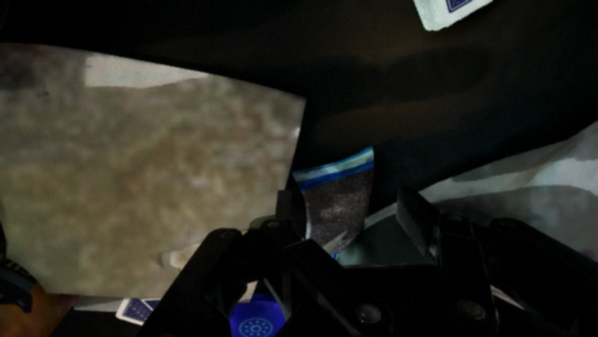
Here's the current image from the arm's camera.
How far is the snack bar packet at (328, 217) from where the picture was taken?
I'd say 18.8 cm.
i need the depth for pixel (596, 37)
I'd say 15.7 cm.
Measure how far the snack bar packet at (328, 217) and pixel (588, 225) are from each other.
Somewhere around 18.8 cm.
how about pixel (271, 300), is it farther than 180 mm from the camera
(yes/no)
yes
